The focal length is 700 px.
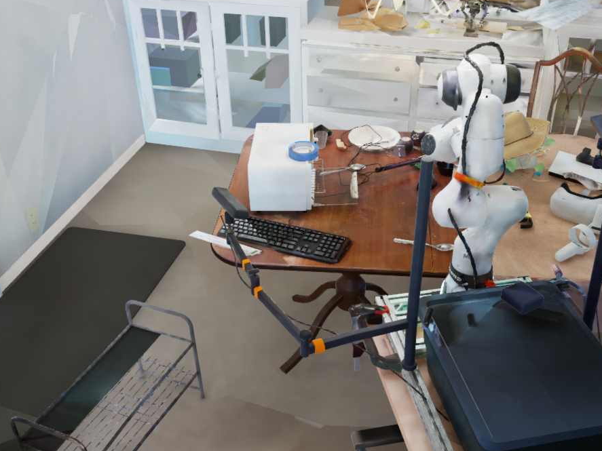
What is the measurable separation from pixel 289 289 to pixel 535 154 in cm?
131.5

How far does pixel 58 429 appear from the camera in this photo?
235.9cm

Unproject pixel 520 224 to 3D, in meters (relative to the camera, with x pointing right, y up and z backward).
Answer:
(0.777, 0.002, -2.465)

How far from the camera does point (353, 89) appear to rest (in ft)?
13.45

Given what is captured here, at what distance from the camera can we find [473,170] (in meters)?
1.80

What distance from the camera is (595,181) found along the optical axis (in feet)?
8.44

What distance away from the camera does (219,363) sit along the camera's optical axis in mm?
3023

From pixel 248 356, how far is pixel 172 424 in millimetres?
462

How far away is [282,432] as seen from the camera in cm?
270.7

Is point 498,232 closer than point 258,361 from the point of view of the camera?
Yes

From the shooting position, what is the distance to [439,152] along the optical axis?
2243 mm

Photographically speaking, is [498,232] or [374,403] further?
[374,403]

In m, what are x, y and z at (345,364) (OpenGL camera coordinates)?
(0.193, -0.600, -3.002)

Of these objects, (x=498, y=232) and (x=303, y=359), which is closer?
(x=498, y=232)

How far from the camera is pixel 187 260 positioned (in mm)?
3643

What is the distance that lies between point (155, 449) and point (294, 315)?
36.32 inches

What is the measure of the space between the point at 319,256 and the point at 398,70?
1.95 metres
